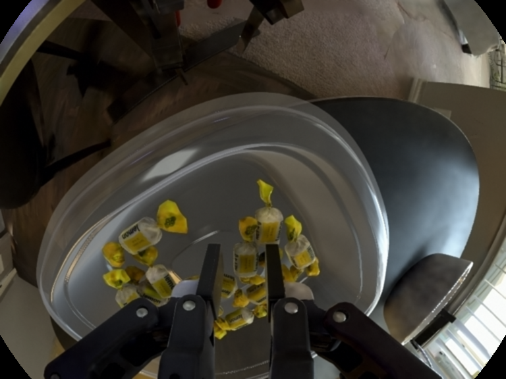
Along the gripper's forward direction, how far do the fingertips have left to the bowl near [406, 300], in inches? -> I'd say 0.7 inches.
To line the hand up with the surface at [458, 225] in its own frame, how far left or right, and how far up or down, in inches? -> In the tool frame, pointing the fingers straight at the surface at [458, 225] calls for a shift of 16.1 inches to the right and 3.2 inches down.
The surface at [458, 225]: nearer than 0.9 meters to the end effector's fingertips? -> yes
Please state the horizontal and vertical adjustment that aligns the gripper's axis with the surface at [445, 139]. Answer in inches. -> Move 8.3 inches to the right and 2.9 inches up.
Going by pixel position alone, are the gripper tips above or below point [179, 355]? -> In the photo, the gripper tips are above point [179, 355].
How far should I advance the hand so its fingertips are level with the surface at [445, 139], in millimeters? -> Around 63 millimeters to go.
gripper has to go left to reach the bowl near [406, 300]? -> no
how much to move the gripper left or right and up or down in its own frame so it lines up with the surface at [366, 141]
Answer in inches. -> To center the surface at [366, 141] on the tool axis, the gripper moves 3.1 inches to the right and 2.4 inches up.
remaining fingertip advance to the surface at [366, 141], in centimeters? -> 3.2 centimeters in the pointing direction.
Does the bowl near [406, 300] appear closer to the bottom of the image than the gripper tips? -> Yes.
